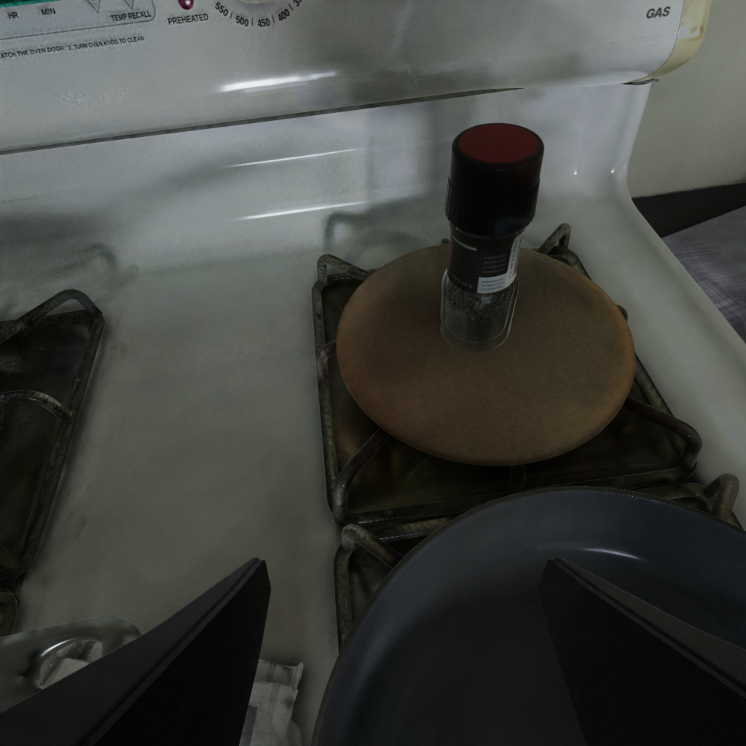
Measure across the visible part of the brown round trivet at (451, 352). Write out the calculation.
True size ≈ 17.7 cm
Edges: (336, 346), (635, 364)
Apparent size = √((635 − 336)² + (364 − 346)²) = 300 px
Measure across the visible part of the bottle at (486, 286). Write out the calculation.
True size ≈ 4.2 cm
Edges: (441, 282), (517, 290)
Apparent size = √((517 − 441)² + (290 − 282)²) = 76 px
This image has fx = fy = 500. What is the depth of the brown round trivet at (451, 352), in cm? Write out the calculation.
Depth = focal length × true size ÷ apparent size = 500 × 17.7 ÷ 300 = 29.5 cm
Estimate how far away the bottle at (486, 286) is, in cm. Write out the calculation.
Depth = focal length × true size ÷ apparent size = 500 × 4.2 ÷ 76 = 27.6 cm
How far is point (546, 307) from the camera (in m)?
0.325
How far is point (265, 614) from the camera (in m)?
0.104
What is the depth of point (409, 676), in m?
0.202
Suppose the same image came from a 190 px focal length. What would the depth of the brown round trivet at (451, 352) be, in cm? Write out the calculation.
Depth = focal length × true size ÷ apparent size = 190 × 17.7 ÷ 300 = 11.2 cm
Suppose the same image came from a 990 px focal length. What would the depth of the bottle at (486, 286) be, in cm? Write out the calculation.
Depth = focal length × true size ÷ apparent size = 990 × 4.2 ÷ 76 = 54.7 cm
